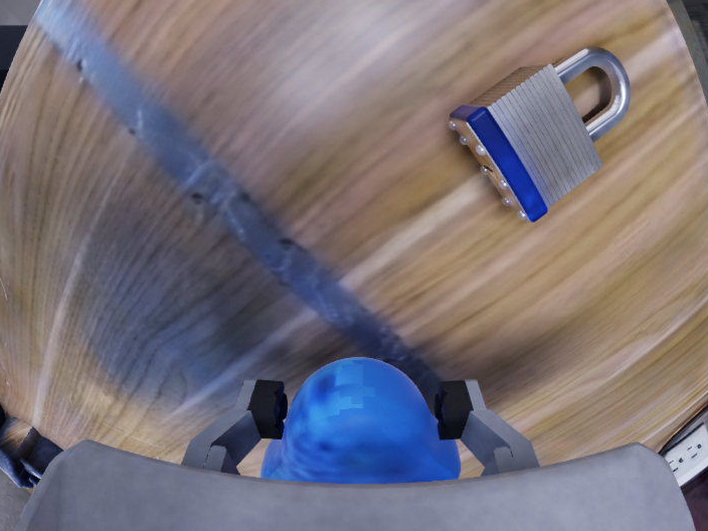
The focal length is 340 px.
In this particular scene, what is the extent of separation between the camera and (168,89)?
0.110 m

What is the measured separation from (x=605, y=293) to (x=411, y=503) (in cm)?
15.1

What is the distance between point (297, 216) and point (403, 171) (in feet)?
0.149

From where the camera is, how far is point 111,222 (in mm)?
137

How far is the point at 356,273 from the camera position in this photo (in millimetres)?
146

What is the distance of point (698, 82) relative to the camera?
0.090 m

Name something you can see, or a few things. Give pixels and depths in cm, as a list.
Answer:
- padlock (505, 138): 9.4 cm
- white power outlet box (681, 457): 22.9 cm

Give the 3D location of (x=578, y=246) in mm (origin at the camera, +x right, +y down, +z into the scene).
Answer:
(105, -9, 137)

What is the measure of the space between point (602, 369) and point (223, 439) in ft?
0.724

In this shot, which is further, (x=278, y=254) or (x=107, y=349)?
(x=107, y=349)

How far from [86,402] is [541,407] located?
35.4 cm

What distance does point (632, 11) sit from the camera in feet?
0.271

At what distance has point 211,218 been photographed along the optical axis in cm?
13.6

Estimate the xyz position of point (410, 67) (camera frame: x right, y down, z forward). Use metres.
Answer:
(0.020, -0.070, 0.107)

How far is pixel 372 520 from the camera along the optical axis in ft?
0.214

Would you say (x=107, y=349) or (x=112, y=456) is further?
(x=107, y=349)

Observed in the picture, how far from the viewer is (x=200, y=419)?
0.204m

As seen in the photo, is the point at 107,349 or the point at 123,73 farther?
the point at 107,349
